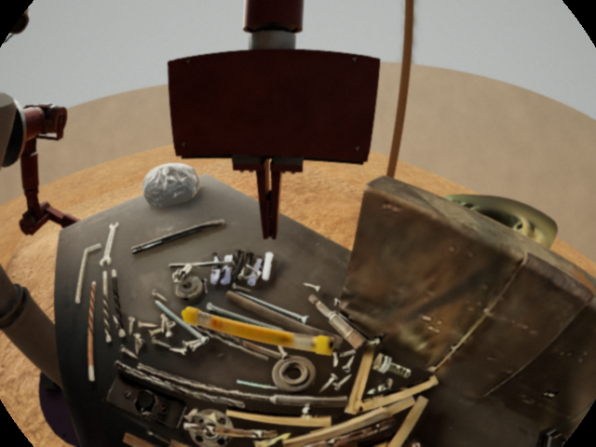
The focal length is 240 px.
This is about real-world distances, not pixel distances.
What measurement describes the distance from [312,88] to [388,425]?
240 millimetres

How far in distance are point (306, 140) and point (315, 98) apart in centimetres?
3.3

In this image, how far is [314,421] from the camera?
0.388 feet

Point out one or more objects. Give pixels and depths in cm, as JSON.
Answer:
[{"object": "wooden strip", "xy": [290, 419], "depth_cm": 11.9}, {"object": "yellow tube", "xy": [293, 340], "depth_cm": 16.3}, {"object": "thick metal ring", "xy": [305, 371], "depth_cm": 15.1}, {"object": "metal plate", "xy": [131, 390], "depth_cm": 11.9}, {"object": "metal disc", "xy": [196, 436], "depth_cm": 10.2}]

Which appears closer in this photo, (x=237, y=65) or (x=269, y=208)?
(x=237, y=65)

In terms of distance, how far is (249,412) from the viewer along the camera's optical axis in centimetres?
12.2

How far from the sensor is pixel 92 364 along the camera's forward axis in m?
0.124

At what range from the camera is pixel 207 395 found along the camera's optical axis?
0.128 meters

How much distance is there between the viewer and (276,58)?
139 millimetres

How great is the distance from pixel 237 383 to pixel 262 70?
8.94 inches

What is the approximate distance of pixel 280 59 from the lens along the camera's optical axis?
13.9 centimetres

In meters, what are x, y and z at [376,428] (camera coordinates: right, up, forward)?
(0.052, -0.135, 0.109)

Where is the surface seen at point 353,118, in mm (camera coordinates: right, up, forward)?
(41, 77, 161)

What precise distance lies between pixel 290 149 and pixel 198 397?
0.643ft

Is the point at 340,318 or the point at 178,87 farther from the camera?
the point at 340,318

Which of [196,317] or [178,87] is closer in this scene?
[178,87]

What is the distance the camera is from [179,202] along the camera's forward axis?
37.3 cm

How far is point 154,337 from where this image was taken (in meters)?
0.161
